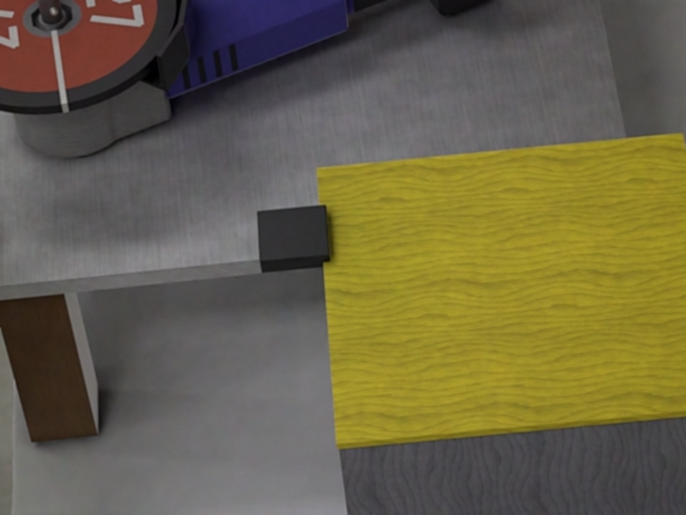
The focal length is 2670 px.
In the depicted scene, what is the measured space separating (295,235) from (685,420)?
0.729 ft

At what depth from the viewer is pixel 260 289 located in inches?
65.13

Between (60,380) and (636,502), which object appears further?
(60,380)

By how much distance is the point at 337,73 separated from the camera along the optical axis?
1561 mm

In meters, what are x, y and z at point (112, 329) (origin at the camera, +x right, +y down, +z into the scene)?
(-0.142, 0.044, 1.642)

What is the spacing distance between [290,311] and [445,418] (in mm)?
373

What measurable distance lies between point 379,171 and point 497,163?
61 mm

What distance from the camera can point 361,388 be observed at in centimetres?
129.5

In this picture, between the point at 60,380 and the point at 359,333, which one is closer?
the point at 359,333

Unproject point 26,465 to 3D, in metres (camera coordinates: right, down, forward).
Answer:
(-0.187, 0.123, 1.578)

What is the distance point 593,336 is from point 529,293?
42 mm

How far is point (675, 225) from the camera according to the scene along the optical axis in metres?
1.348

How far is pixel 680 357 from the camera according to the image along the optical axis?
129.2 centimetres

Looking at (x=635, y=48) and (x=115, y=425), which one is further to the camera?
(x=635, y=48)

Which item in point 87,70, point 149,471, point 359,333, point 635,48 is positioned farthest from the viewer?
point 635,48

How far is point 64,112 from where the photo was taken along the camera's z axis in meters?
1.499

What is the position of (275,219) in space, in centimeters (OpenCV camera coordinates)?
(-3.5, -2.0, 136.4)

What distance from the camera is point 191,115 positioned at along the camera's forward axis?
1.547 metres

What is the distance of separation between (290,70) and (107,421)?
237mm

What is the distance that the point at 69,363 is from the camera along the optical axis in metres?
1.533

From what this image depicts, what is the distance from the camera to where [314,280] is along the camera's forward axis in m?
1.656

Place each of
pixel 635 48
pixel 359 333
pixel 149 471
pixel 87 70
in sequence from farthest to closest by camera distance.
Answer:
pixel 635 48
pixel 149 471
pixel 87 70
pixel 359 333

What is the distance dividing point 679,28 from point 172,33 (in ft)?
1.472
